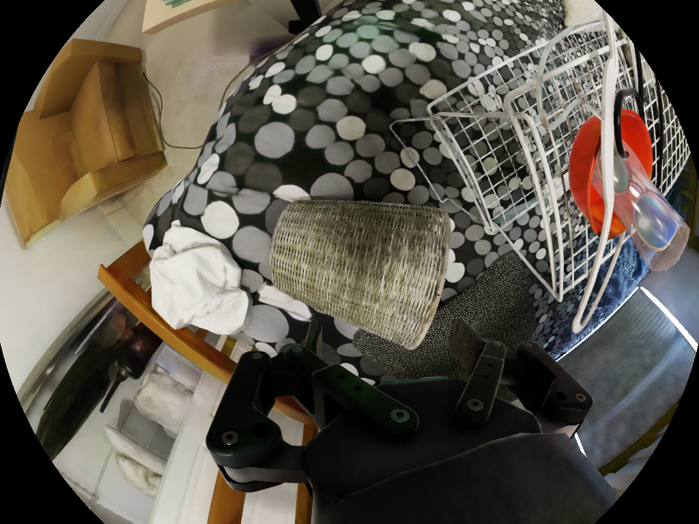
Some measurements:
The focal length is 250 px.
Which has more distance from the camera: the woven basket @ x=380, y=298 or the surface at x=366, y=343? Reply in plain English.
When the surface at x=366, y=343 and the woven basket @ x=380, y=298 are compared by camera distance, the farther is the surface at x=366, y=343.
How much more distant from the viewpoint is the white wire rack @ x=480, y=199 than the white plastic hanger @ x=605, y=151? Reply in plain English.
How much farther the white wire rack @ x=480, y=199 is than the white plastic hanger @ x=605, y=151 from the camera: 26.9 cm.
The wire shelf @ x=543, y=207 is how far from the camera? Reply in plain English.
From the lens, the wire shelf @ x=543, y=207 is about 17.1 cm away.
